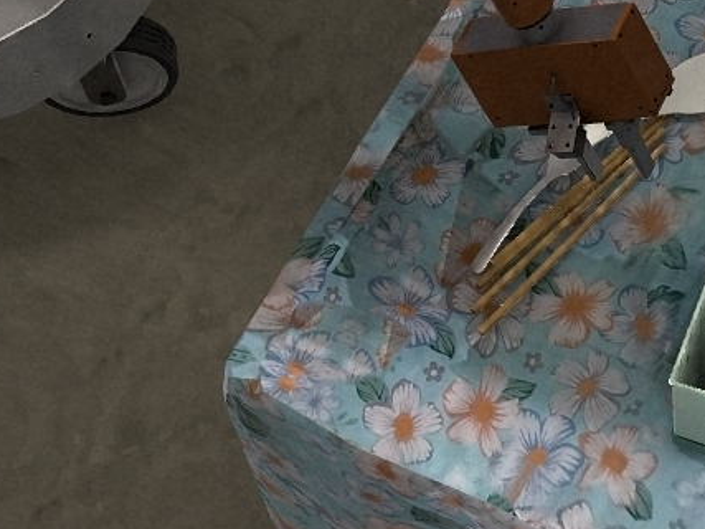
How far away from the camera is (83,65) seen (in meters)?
2.652

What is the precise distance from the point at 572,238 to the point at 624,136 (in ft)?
0.753

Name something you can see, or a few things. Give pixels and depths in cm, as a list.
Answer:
- steel spoon [555, 171]: 222.9 cm
- chopstick [494, 293]: 218.5 cm

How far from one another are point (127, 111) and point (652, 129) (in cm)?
81.2

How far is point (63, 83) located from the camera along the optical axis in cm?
265.3

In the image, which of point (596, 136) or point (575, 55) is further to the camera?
point (596, 136)

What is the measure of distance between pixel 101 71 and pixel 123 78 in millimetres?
44

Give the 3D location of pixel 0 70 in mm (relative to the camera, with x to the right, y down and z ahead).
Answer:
(-366, -202, 2573)

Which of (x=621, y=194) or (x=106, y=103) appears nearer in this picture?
(x=621, y=194)

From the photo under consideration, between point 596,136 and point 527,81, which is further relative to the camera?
point 596,136

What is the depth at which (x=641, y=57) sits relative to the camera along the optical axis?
1918 millimetres

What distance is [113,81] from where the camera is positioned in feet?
9.016

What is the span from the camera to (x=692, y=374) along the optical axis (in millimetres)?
2087

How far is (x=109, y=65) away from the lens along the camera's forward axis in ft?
8.907

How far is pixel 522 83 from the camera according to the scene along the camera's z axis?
77.63 inches

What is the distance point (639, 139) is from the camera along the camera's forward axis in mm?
2004

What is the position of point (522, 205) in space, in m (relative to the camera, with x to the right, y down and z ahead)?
(0.152, -0.052, 2.210)

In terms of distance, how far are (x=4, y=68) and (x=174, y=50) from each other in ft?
0.868
